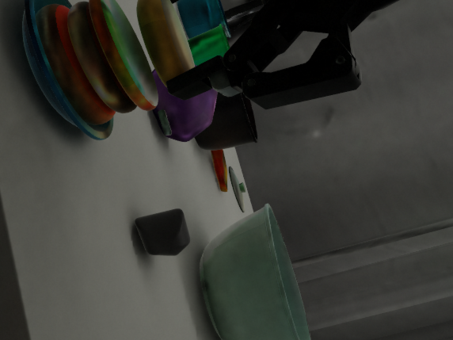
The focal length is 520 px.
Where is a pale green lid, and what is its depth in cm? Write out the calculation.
Location: (237, 193)
Endpoints: (231, 167), (244, 205)
Size in the image = sqrt((244 - 231)^2 + (205 - 167)^2) = 40 px
Real size ≈ 7.7 cm
Distance from the camera = focal length * real size / size in the image = 520 * 7.7 / 40 = 100.1 cm
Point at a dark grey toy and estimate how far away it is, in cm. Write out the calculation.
Location: (157, 234)
Endpoints: (141, 240), (187, 228)
Size in the image = sqrt((187 - 141)^2 + (240 - 228)^2) = 48 px
Real size ≈ 3.3 cm
Distance from the camera = focal length * real size / size in the image = 520 * 3.3 / 48 = 35.8 cm
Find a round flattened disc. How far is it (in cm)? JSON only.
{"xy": [116, 32], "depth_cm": 27.2}
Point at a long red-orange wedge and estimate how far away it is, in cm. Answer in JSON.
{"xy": [222, 174], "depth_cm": 77.0}
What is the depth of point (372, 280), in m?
1.263
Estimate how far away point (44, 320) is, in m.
0.217
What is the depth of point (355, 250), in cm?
126.7
